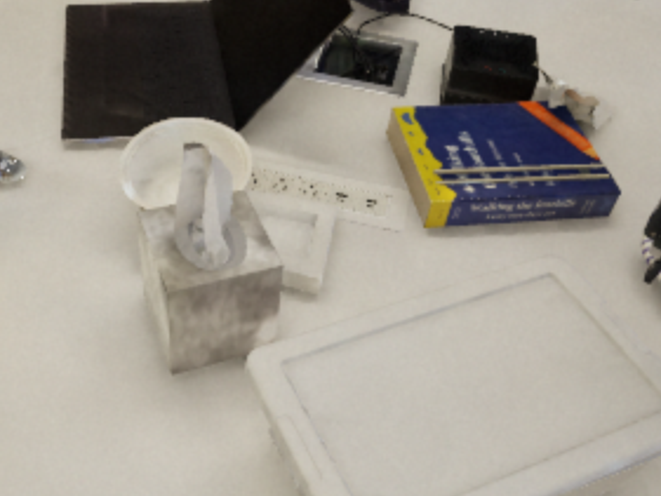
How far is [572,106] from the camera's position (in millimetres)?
1121

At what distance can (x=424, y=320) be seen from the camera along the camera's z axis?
2.351 feet

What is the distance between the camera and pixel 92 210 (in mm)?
939

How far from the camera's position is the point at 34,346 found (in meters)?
0.792

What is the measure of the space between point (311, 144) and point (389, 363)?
466mm

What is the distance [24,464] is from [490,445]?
1.344 feet

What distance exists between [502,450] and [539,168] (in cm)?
47.1

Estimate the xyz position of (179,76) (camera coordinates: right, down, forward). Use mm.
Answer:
(-219, -245, 1126)

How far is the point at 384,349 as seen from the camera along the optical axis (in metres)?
0.689

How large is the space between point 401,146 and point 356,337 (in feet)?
1.369

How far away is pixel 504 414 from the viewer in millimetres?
658

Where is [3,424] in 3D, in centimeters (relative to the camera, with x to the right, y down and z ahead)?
(-31.2, 16.8, 72.7)

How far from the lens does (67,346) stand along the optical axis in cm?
79.8

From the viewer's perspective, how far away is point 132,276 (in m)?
0.875
